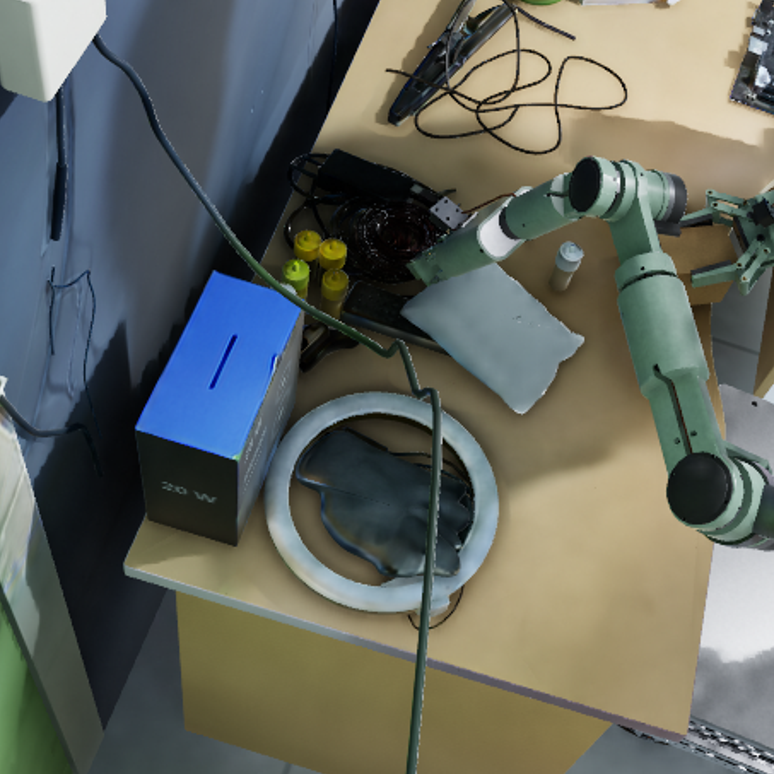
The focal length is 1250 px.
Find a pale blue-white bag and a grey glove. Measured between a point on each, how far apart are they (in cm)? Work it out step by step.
Pale blue-white bag: pixel (489, 328), depth ≈ 146.3 cm
Grey glove: pixel (397, 489), depth ≈ 133.2 cm
Gap in the image plane ≈ 19.3 cm
Depth gap = 146.3 - 133.2 = 13.1 cm
Total distance = sqrt(gap in the image plane^2 + depth gap^2) = sqrt(19.3^2 + 13.1^2) = 23.3 cm
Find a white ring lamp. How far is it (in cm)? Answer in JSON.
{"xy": [368, 600], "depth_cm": 126.0}
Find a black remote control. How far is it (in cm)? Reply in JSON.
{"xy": [380, 308], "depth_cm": 146.3}
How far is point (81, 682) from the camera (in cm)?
159.7
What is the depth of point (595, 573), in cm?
135.5
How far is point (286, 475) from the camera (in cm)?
131.8
